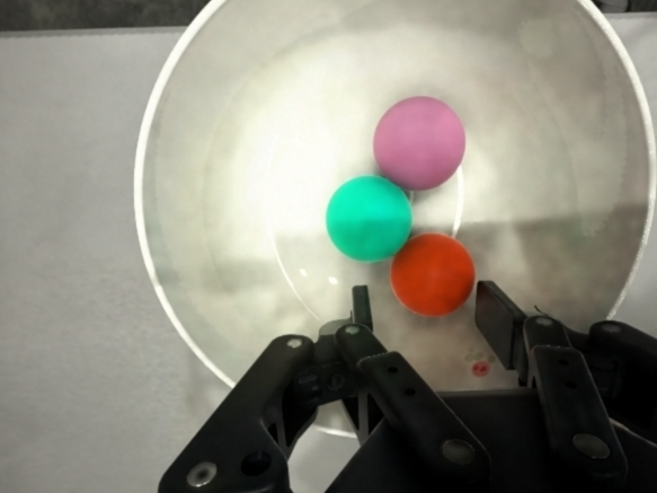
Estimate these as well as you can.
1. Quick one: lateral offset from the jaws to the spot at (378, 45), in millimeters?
20 millimeters to the left
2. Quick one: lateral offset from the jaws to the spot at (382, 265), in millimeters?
15 millimeters to the left
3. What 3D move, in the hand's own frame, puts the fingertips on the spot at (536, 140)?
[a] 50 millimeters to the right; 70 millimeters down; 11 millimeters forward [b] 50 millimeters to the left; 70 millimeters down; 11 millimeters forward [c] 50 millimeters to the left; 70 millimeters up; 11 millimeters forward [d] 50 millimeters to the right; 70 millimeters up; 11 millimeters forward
d
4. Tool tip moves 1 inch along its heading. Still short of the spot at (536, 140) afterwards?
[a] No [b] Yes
a
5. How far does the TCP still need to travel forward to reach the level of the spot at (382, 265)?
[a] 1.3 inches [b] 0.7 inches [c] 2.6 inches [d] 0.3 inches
a
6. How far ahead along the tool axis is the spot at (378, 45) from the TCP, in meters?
0.016 meters
